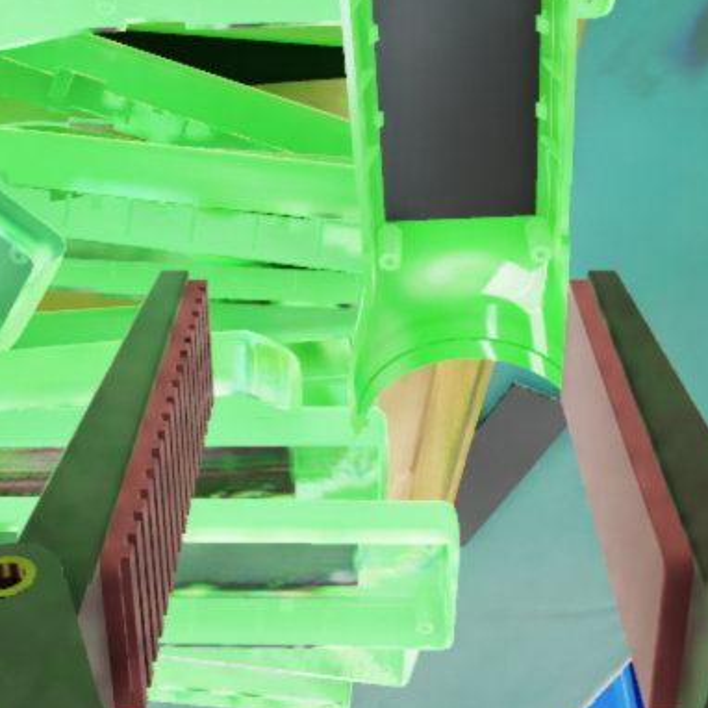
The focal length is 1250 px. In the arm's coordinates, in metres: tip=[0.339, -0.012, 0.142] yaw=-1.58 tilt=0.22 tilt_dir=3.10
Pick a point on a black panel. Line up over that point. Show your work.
Black panel: pixel (473, 47)
Where the gripper would land: (386, 136)
Gap right in the picture ≈ 0.016 m
Gap up in the picture ≈ 0.019 m
Picture right, in the arm's axes = (cos(yaw), sin(yaw)) = (cos(-1.58), sin(-1.58)) = (-0.009, -1.000)
Picture up, in the arm's axes = (-sin(yaw), cos(yaw)) = (1.000, -0.009)
Move = gap right × picture right + gap up × picture up = 0.016 × (-0.009, -1.000) + 0.019 × (1.000, -0.009) = (0.019, -0.016) m
Goal = tip + move = (0.339, -0.012) + (0.019, -0.016) = (0.358, -0.028) m
Length of the move = √(0.019² + (-0.016)²) = 0.025 m
Lined up before moving (within 0.02 m)? 0.025 ≥ 0.02, so no
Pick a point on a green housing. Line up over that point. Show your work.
Green housing: pixel (373, 547)
Where the gripper would land: (386, 136)
Gap right in the picture ≈ -0.003 m
Gap up in the picture ≈ -0.120 m
Picture right, in the arm's axes = (cos(yaw), sin(yaw)) = (cos(-1.58), sin(-1.58)) = (-0.009, -1.000)
Picture up, in the arm's axes = (-sin(yaw), cos(yaw)) = (1.000, -0.009)
Move = gap right × picture right + gap up × picture up = -0.003 × (-0.009, -1.000) + (-0.120) × (1.000, -0.009) = (-0.120, 0.004) m
Goal = tip + move = (0.339, -0.012) + (-0.120, 0.004) = (0.219, -0.008) m
Length of the move = √((-0.120)² + 0.004²) = 0.120 m
Lined up before moving (within 0.02 m)? 0.120 ≥ 0.02, so no
